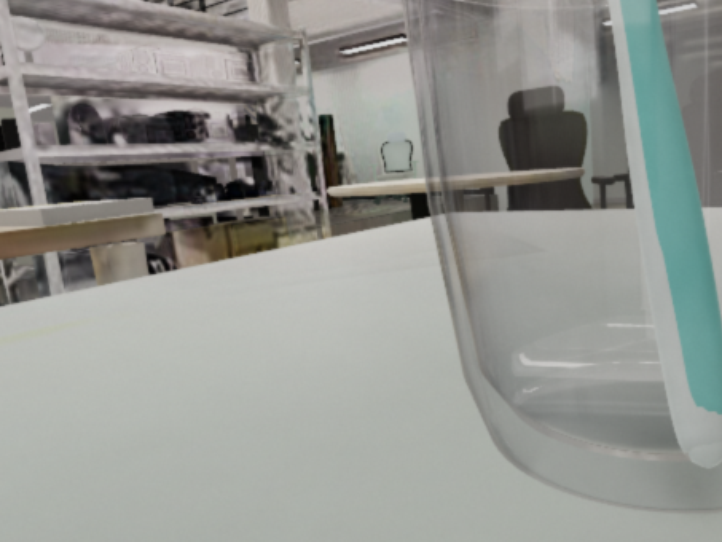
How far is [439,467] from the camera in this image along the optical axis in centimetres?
10.2

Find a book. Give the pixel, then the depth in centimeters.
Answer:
(72, 212), 108.0 centimeters

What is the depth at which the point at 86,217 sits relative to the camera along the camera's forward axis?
3.608 ft

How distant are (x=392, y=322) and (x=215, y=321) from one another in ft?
0.240

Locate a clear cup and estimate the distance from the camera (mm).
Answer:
(633, 133), 60 mm

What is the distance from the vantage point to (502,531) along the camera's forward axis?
81 millimetres

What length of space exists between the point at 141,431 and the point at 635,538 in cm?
10.6

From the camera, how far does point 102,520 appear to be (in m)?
0.105

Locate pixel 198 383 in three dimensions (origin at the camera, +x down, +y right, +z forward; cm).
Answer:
(3.0, -3.9, 16.7)

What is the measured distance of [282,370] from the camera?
16.7cm

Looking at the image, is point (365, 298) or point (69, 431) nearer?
point (69, 431)

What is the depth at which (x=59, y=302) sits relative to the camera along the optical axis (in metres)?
0.318

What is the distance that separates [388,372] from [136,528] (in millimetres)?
69

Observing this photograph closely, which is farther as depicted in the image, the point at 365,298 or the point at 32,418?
the point at 365,298

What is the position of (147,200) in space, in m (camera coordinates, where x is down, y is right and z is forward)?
(-0.133, -0.373, 1.192)

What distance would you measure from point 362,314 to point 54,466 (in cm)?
10.8

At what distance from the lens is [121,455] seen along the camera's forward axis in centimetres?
12.9

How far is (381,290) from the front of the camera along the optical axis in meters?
0.253
